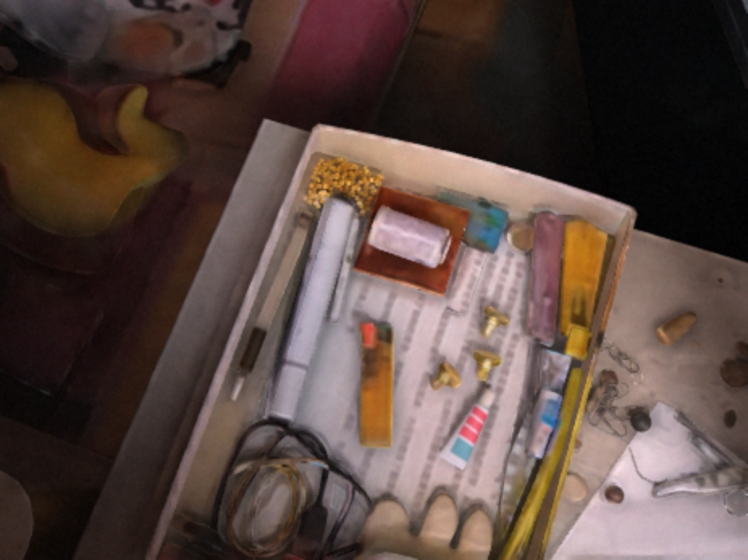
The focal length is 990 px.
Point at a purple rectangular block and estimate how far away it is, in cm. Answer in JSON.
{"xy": [546, 302], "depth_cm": 62.0}
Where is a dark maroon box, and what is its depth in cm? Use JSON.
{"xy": [36, 355], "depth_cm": 93.3}
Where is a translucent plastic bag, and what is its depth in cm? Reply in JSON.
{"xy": [52, 10], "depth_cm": 103.9}
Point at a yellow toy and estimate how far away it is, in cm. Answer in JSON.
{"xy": [65, 152], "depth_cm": 92.8}
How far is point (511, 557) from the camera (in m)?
0.563
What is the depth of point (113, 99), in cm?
93.5
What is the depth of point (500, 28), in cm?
151.0
